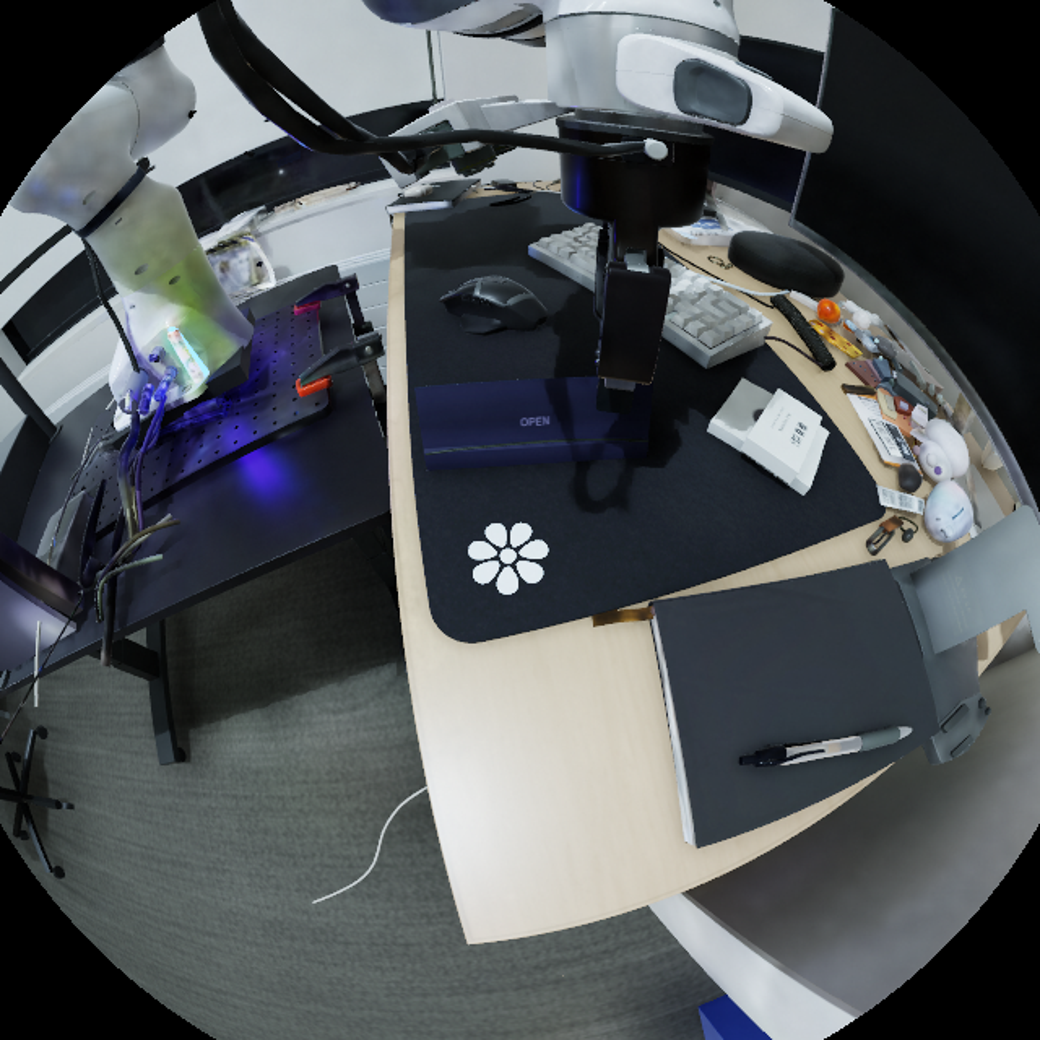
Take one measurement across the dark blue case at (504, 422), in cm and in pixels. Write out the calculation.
Real size ≈ 16.4 cm
Edges: (421, 428), (649, 414)
Apparent size = sqrt((649 - 421)^2 + (428 - 414)^2) = 228 px
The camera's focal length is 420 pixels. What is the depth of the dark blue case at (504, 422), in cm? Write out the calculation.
Depth = focal length * real size / apparent size = 420 * 16.4 / 228 = 30.2 cm
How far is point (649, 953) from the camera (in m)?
0.544
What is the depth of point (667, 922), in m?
0.362
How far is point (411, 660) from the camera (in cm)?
23.3
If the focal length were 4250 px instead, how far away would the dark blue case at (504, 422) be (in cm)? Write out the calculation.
Depth = focal length * real size / apparent size = 4250 * 16.4 / 228 = 305.7 cm
